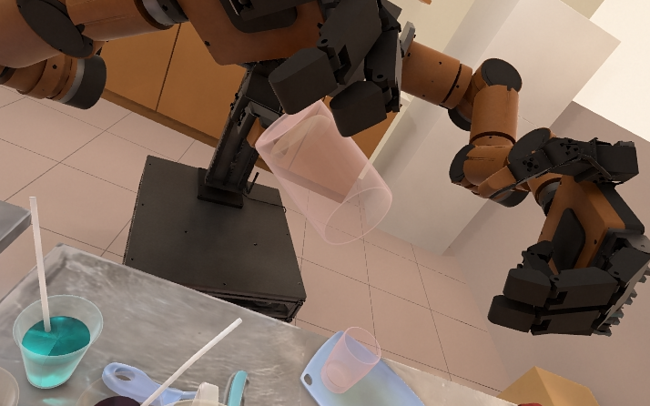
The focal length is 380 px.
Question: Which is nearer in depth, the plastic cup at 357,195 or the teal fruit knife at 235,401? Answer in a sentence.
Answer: The plastic cup is nearer the lens.

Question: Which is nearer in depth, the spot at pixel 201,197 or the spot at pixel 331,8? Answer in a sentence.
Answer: The spot at pixel 331,8 is nearer the lens.

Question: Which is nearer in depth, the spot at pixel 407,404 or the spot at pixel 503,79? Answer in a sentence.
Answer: The spot at pixel 407,404 is nearer the lens.

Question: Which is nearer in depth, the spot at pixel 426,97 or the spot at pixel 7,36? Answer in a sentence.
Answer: The spot at pixel 7,36 is nearer the lens.

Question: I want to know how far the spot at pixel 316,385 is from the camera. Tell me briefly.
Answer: Approximately 572 mm.

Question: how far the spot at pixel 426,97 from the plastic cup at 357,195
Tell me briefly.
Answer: Around 914 mm, point to point.

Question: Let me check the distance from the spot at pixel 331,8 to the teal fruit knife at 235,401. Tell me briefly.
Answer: Around 465 mm, point to point.

